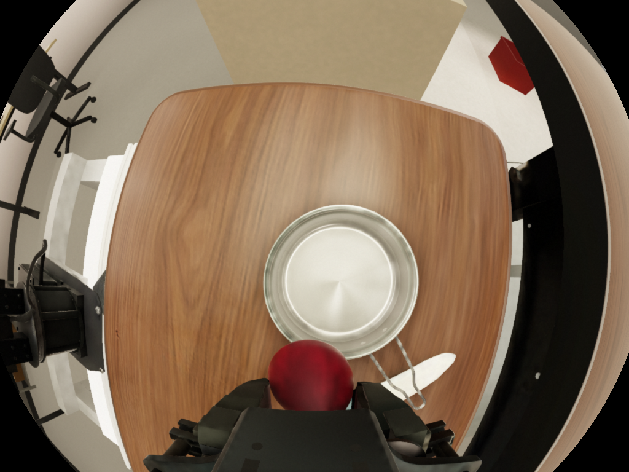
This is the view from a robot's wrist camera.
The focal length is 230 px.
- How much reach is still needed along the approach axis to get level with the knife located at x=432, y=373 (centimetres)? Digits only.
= 5.5
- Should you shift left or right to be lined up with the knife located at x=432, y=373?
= right
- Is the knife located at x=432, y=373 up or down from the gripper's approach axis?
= down
